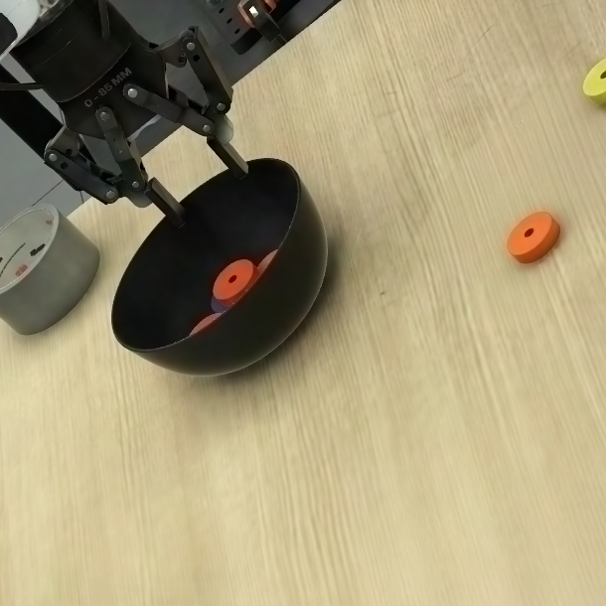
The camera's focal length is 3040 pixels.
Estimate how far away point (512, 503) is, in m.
1.815
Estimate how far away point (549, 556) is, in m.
1.758
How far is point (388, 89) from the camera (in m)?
2.232
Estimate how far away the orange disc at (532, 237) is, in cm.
192.0
